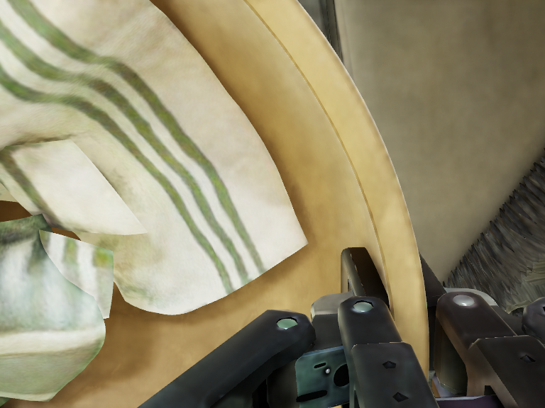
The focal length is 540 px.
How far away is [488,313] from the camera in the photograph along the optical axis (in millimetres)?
119

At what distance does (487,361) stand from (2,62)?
6.38 inches

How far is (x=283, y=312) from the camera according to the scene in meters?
0.12

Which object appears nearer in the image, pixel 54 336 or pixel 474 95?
pixel 54 336

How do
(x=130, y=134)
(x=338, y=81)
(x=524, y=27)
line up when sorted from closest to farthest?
(x=338, y=81) → (x=130, y=134) → (x=524, y=27)

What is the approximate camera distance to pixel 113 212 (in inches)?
9.02

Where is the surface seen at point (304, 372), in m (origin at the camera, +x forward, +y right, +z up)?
(0.117, 0.007, -0.037)

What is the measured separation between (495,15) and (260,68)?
0.644 ft

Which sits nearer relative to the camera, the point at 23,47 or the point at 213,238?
the point at 23,47

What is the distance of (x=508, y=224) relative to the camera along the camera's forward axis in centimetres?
33.9

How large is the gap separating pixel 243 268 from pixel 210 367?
13.1cm

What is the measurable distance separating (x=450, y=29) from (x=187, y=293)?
223mm

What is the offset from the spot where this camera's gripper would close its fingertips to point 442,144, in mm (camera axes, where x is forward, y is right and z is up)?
(185, 80, 63)

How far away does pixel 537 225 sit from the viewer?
0.32 metres

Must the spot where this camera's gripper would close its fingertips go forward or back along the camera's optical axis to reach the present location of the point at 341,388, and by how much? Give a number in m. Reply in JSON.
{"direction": "back", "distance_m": 0.050}

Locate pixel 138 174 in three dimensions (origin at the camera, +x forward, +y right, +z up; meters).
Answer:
(0.251, -0.063, 0.014)

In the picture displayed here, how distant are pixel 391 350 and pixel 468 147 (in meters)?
0.28

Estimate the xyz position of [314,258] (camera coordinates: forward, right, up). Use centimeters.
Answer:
(22.3, 1.8, -2.3)

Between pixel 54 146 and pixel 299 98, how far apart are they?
0.341 ft

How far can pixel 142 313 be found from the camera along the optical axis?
11.44 inches

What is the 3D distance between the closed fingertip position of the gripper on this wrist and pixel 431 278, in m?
0.03

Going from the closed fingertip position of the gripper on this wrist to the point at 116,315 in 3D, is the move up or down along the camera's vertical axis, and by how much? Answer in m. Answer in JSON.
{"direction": "down", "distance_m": 0.039}

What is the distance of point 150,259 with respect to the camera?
0.901 ft

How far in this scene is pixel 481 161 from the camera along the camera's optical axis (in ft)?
1.15

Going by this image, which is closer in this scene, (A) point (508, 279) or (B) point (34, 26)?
(B) point (34, 26)

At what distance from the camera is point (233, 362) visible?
0.11 meters

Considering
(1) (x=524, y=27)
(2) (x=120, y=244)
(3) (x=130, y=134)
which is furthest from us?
(1) (x=524, y=27)
